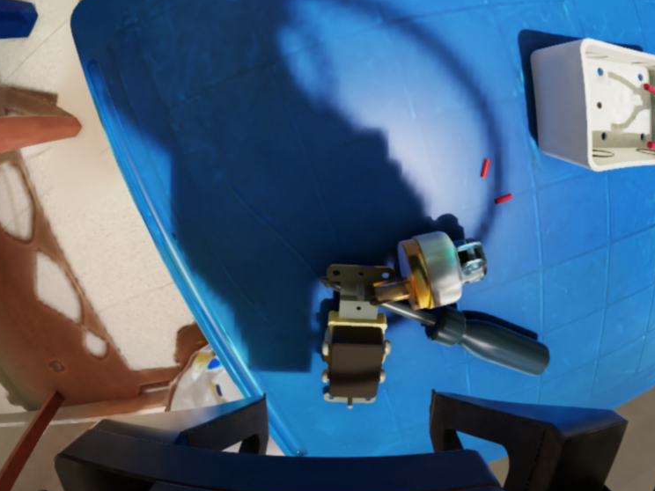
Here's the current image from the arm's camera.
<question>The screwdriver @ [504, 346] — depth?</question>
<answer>Somewhere near 181 mm.</answer>
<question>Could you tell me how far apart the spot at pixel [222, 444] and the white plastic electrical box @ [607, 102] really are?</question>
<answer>239 mm or so.</answer>
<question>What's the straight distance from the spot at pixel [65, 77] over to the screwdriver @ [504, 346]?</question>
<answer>About 895 mm, straight-line.</answer>
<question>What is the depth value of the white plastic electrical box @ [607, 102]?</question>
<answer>Around 147 mm.</answer>
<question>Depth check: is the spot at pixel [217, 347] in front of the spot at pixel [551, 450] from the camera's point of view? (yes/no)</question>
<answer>no</answer>
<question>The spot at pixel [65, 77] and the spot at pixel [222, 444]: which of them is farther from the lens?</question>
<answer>Probably the spot at pixel [65, 77].</answer>
